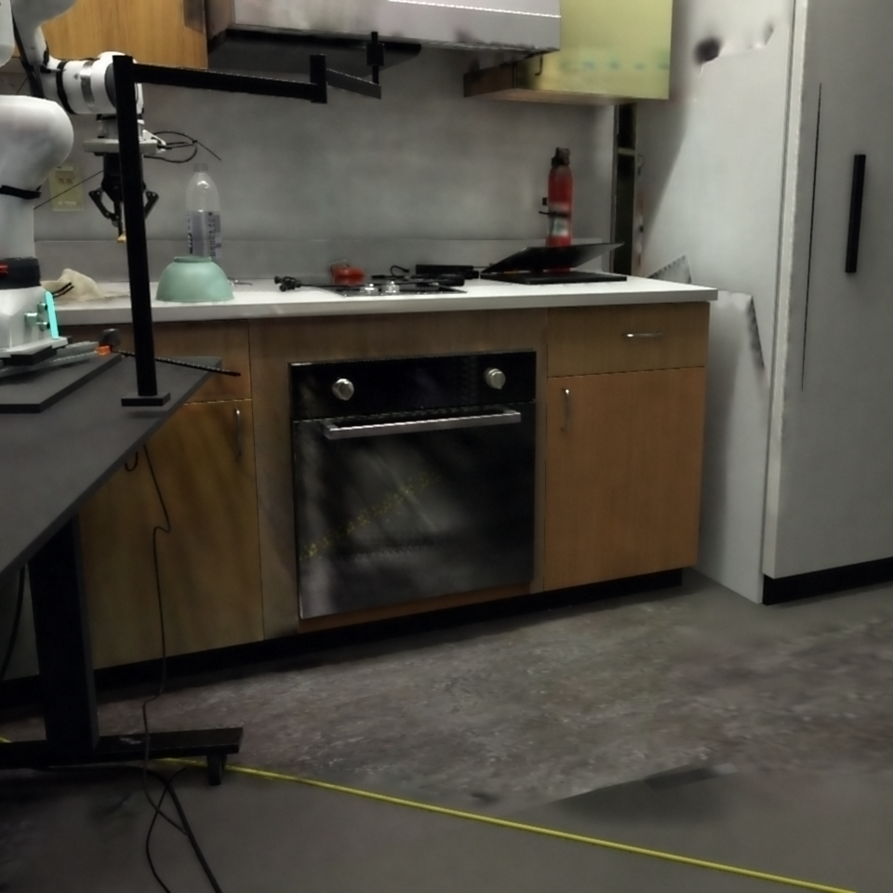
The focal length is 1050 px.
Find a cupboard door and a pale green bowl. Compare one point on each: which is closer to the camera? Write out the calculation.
Cupboard door: pixel (597, 441), depth ≈ 273.0 cm
Pale green bowl: pixel (197, 272), depth ≈ 224.1 cm
Comparison: 224.1 < 273.0
Closer: pale green bowl
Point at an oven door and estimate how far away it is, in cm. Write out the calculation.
Location: (420, 529)
Edge pixels: (295, 519), (534, 499)
Span in the image = √((534 − 295)² + (519 − 499)²) = 240 px
Real span ≈ 59.7 cm
Distance = focal length × real span ÷ span in the image = 1050 × 59.7 ÷ 240 = 261.2 cm
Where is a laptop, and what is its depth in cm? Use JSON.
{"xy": [585, 254], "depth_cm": 298.1}
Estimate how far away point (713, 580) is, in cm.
310.7
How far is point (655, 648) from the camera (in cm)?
263.6
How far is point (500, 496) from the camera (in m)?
2.61
